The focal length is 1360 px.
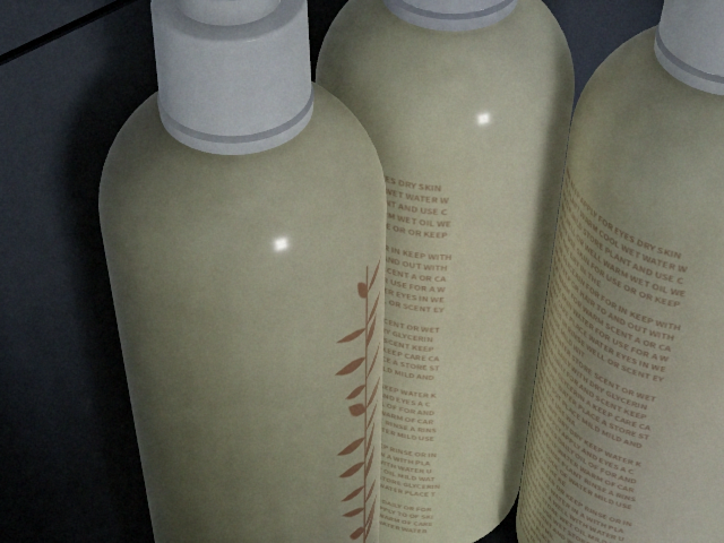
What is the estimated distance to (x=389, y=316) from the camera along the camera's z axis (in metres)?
0.325

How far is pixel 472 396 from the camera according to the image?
0.344 m

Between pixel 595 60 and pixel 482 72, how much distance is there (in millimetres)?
151

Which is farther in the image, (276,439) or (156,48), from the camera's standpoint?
(276,439)

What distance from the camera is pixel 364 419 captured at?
30.6cm

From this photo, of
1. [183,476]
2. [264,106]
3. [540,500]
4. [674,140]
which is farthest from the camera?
[540,500]

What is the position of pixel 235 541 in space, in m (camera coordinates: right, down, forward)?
(-0.029, 0.062, 0.314)

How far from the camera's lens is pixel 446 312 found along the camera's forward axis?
0.321 m

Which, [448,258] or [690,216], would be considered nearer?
[690,216]

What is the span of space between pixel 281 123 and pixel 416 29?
48 mm

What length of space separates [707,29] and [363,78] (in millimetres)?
72

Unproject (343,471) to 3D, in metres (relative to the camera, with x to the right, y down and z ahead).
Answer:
(-0.004, 0.045, 0.309)

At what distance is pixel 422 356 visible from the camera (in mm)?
332

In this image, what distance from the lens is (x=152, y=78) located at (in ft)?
0.961

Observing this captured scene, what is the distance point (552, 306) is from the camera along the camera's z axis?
1.060 ft

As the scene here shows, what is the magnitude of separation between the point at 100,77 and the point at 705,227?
12.8 centimetres

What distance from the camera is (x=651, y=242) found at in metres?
0.280

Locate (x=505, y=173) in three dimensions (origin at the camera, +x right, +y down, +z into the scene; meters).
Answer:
(0.031, -0.021, 0.295)

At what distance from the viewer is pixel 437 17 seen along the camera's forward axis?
0.925 ft

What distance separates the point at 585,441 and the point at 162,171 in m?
0.133

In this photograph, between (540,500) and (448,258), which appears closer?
(448,258)

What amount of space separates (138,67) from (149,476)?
0.318ft

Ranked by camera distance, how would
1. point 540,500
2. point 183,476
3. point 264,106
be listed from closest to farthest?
point 264,106 → point 183,476 → point 540,500
